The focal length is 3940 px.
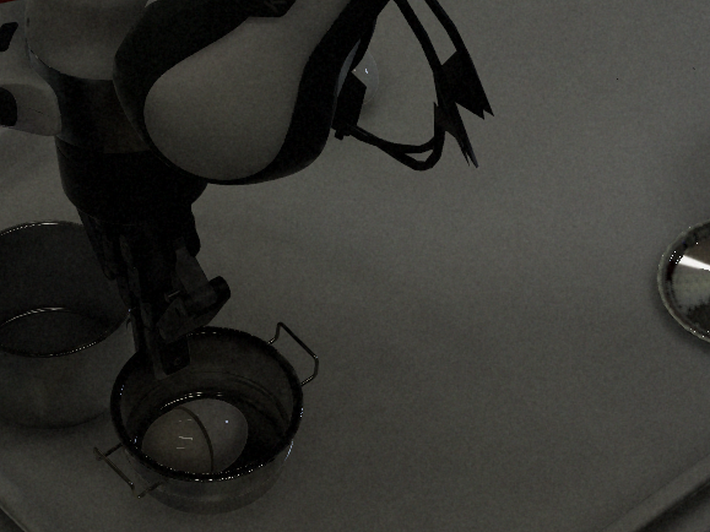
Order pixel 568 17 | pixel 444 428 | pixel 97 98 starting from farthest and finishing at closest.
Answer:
pixel 568 17, pixel 444 428, pixel 97 98

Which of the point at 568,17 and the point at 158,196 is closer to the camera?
the point at 158,196

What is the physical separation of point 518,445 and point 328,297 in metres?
0.147

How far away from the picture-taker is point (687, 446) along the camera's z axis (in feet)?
6.931

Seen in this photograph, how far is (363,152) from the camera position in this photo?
7.394ft

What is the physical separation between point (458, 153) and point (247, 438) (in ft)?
1.008

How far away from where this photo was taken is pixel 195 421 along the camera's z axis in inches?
78.55

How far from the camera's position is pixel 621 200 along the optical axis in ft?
7.318

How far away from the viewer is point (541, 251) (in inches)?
86.78

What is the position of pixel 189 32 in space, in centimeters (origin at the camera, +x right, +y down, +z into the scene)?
(-7.2, -10.2, 171.0)

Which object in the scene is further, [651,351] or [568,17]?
[568,17]

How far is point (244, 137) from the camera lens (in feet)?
5.668

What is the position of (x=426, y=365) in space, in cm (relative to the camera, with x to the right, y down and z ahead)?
(3.9, 5.5, 214.9)

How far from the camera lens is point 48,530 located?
80.28 inches

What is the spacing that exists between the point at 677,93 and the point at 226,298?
0.448 metres

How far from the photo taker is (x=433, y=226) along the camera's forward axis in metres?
2.217

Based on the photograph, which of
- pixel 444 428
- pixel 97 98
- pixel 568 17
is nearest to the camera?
pixel 97 98

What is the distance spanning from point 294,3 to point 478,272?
0.527m

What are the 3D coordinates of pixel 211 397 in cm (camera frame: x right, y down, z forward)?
(-7.5, 6.9, 205.2)

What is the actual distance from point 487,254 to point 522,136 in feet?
0.306

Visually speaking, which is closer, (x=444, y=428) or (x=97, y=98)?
(x=97, y=98)

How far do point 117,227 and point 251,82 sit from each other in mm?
269

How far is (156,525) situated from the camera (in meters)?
2.074
